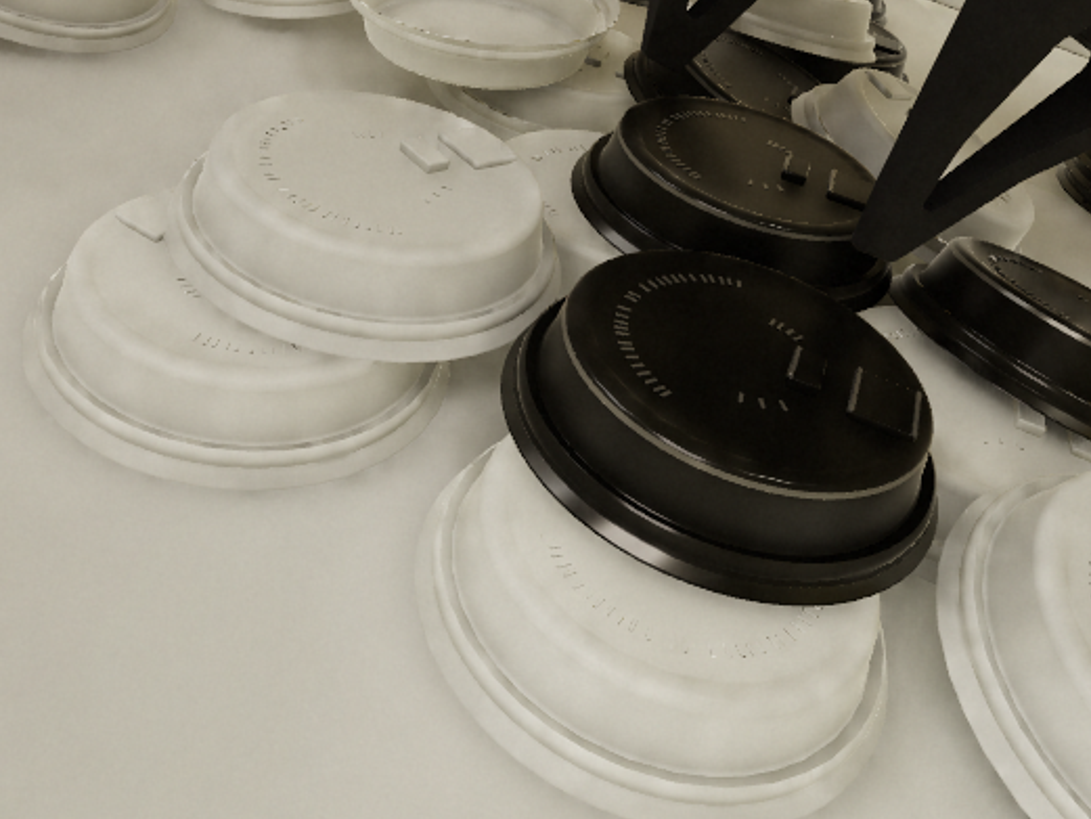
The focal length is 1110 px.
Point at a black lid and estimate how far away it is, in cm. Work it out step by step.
Position in the image: (763, 407)
Edges: (529, 326), (935, 529)
Span in the image = sqrt((935 - 529)**2 + (529 - 326)**2) = 454 px
Real span ~ 8.1 cm
Distance from the camera = focal length * real span / span in the image = 1110 * 8.1 / 454 = 19.8 cm
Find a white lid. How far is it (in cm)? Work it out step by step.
Position in the image: (120, 296)
Edges: (57, 270), (368, 468)
Span in the image = sqrt((368 - 57)**2 + (468 - 270)**2) = 369 px
Real span ~ 6.9 cm
Distance from the camera = focal length * real span / span in the image = 1110 * 6.9 / 369 = 20.8 cm
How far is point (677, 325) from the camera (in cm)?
20.4
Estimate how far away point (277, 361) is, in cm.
19.9
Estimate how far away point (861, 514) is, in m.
0.179
